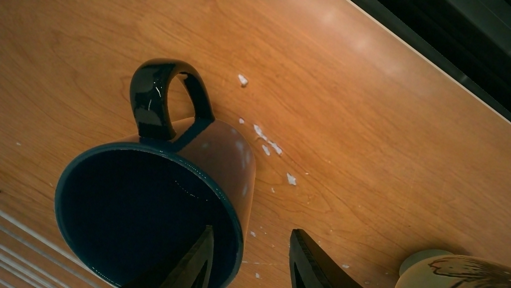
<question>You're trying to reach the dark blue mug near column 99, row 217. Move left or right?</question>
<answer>Left</answer>
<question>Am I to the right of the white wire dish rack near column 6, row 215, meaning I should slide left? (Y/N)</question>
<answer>Y</answer>
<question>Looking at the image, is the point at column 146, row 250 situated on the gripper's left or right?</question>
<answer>Left</answer>
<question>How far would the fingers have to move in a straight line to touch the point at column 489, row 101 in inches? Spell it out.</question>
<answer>Eight inches</answer>
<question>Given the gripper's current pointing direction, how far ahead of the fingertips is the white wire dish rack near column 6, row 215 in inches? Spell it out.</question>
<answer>Three inches</answer>
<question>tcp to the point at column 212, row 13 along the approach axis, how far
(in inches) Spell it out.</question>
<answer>Three inches</answer>
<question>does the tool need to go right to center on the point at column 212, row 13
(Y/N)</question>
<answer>N</answer>
